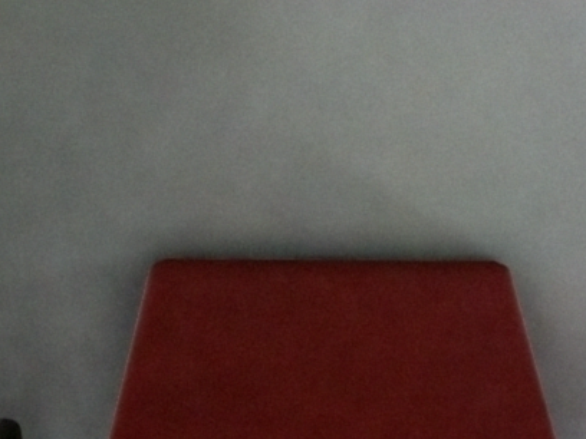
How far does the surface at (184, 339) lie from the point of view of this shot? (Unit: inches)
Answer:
5.6 inches
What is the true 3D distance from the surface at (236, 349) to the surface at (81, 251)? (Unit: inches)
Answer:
1.3 inches
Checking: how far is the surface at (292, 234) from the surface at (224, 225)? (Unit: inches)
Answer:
0.4 inches
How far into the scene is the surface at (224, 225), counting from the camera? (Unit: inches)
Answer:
6.2 inches
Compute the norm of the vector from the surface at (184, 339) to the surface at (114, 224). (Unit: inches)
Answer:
0.9 inches
